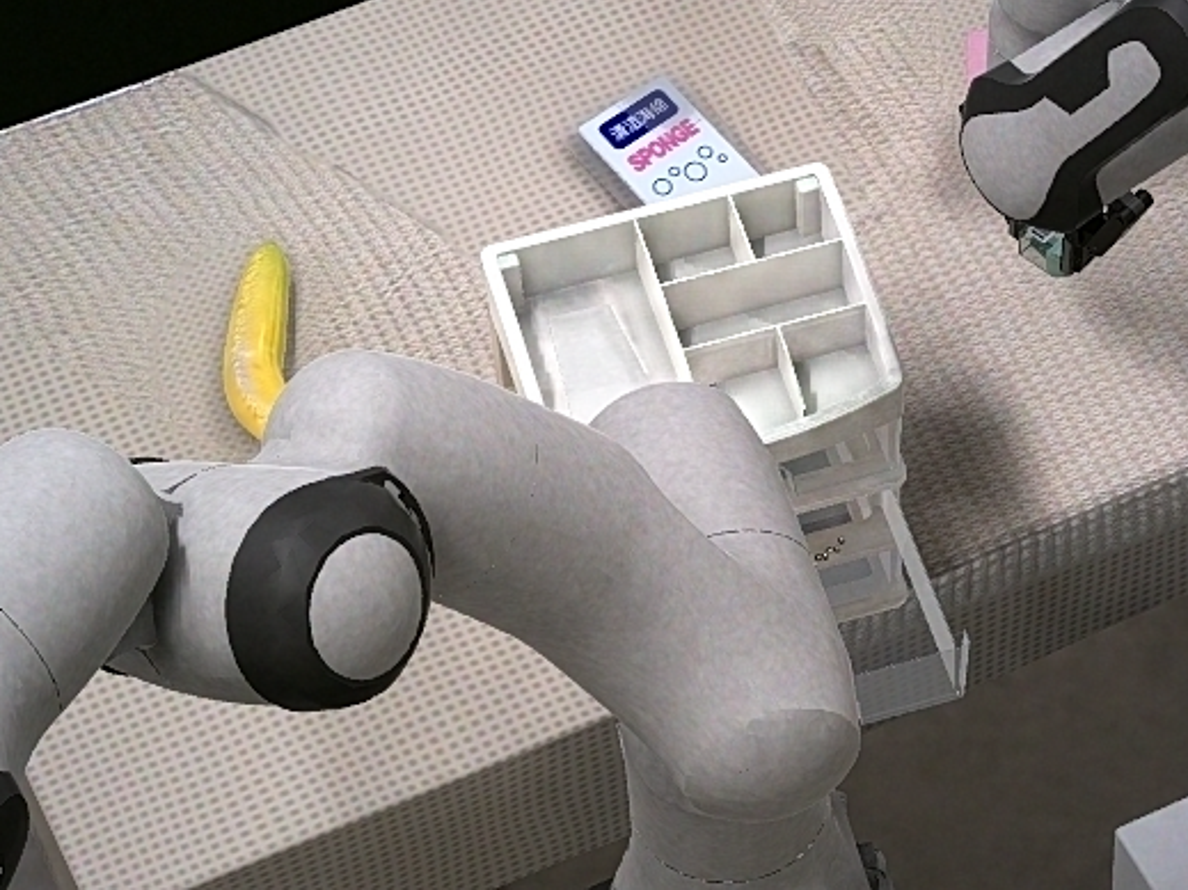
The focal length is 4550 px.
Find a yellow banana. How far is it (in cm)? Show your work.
Position in the image: (248, 390)
Endpoints: (226, 339), (285, 341)
Size in pixels = √((285 − 226)² + (341 − 339)²) = 59 px
Real size ≈ 3.7 cm
Distance = focal length × real size ÷ size in pixels = 4550 × 3.7 ÷ 59 = 285.3 cm
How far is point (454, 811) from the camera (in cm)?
273.1
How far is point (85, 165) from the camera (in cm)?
301.0
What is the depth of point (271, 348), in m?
2.87
